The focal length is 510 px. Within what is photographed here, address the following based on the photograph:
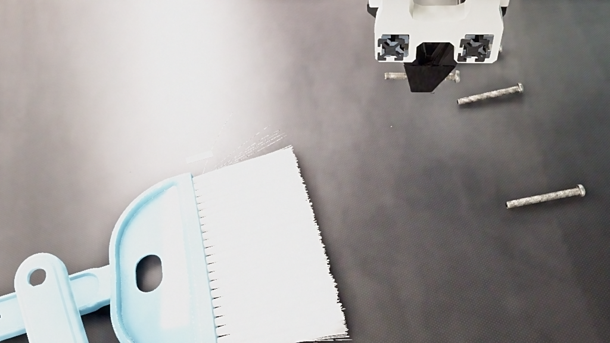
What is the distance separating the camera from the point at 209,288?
27.4 cm

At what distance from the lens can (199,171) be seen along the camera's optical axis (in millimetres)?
334

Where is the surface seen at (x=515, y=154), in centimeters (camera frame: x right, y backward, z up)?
(12.7, -30.7, 1.0)

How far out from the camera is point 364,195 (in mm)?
305

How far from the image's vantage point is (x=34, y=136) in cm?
37.7

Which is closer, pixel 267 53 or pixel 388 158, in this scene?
pixel 388 158

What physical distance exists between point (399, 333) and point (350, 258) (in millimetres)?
48

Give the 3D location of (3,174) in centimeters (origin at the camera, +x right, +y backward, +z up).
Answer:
(-21.3, -35.8, -0.2)

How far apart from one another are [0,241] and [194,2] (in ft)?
0.825

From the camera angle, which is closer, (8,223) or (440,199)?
(440,199)

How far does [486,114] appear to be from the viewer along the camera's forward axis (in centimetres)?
32.8

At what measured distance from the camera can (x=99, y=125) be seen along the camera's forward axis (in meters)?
0.373

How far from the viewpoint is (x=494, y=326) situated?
9.81 inches

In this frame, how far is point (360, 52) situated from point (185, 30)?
0.152m

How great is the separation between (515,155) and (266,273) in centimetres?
16.5

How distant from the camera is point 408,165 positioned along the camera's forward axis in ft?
1.027

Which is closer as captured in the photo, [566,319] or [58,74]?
[566,319]

